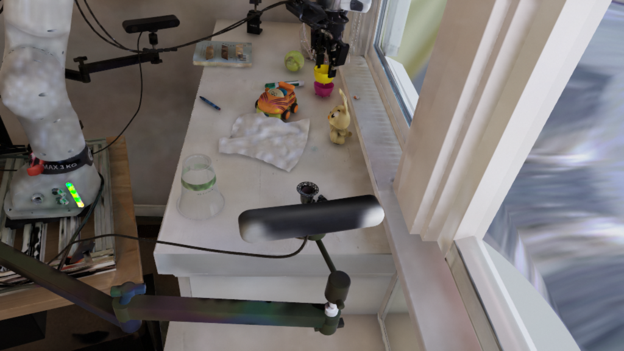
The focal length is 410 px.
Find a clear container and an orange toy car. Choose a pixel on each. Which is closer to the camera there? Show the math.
Clear container: at (203, 190), depth ≈ 77.5 cm
Orange toy car: at (281, 95), depth ≈ 107.8 cm
Depths: 77.5 < 107.8
Closer: clear container
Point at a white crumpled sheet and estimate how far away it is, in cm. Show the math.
Pixel: (252, 131)
Edges: (232, 126), (304, 146)
Span in the image = sqrt((304 - 232)^2 + (146 - 126)^2) = 75 px
Real span ≈ 19.1 cm
Distance = focal length * real span / span in the image = 410 * 19.1 / 75 = 104.4 cm
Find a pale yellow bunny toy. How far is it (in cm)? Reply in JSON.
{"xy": [337, 131], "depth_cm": 101.8}
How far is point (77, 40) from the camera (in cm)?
161.8
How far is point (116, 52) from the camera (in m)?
1.661
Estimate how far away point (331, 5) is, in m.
0.949
